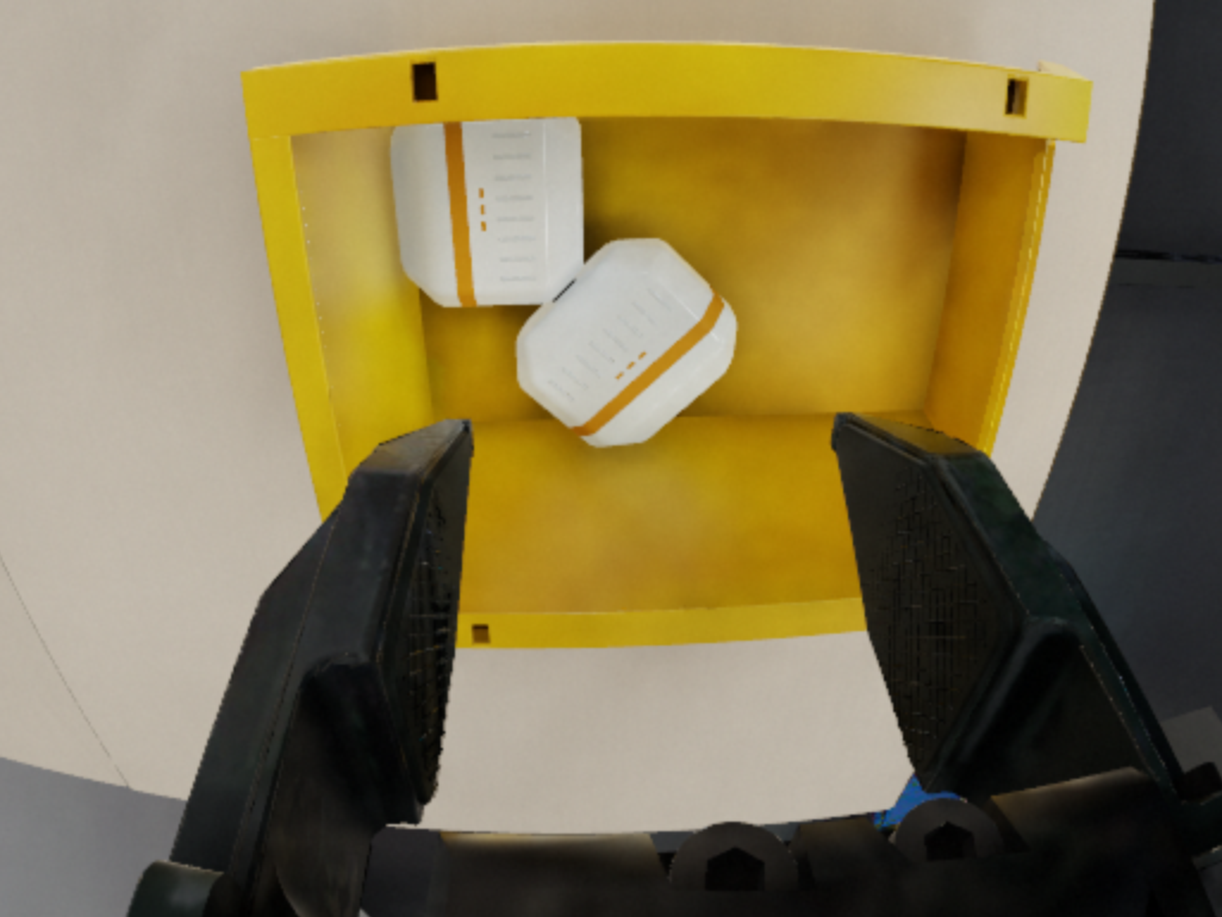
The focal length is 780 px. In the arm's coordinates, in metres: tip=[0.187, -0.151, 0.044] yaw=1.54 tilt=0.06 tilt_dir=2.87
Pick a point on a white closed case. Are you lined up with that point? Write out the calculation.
White closed case: at (663, 346)
Going straight down, the gripper lands at: (616, 223)
Offset right in the picture ≈ 0.011 m
Offset up in the picture ≈ -0.025 m
Picture right, in the arm's axes = (cos(yaw), sin(yaw)) = (cos(1.54), sin(1.54)) = (0.031, 1.000)
Picture up, in the arm's axes = (-sin(yaw), cos(yaw)) = (-1.000, 0.031)
Move = offset right × picture right + offset up × picture up = 0.011 × (0.031, 1.000) + (-0.025) × (-1.000, 0.031) = (0.025, 0.010) m
Goal = tip + move = (0.187, -0.151) + (0.025, 0.010) = (0.212, -0.141) m
Distance to move = √(0.025² + 0.010²) = 0.027 m
Lined up (within 0.02 m)? 0.027 ≥ 0.02, so no
